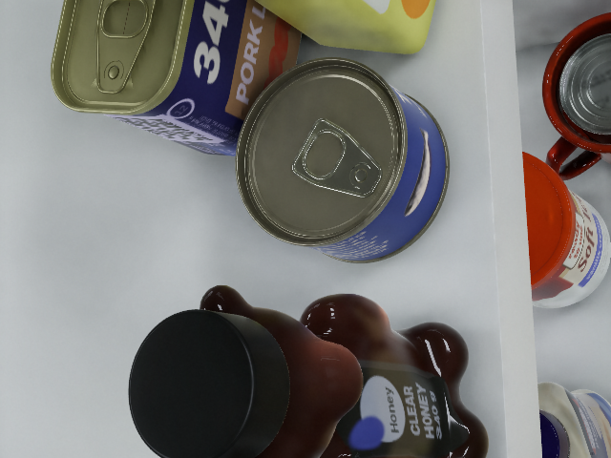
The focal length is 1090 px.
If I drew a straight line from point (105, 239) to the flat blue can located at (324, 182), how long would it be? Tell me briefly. Looks like 13.3 cm.
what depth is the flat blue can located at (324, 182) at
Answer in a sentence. That's 37.9 cm.
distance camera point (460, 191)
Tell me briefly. 39.4 cm, roughly.
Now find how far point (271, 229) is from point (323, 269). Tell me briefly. Close to 3.9 cm.
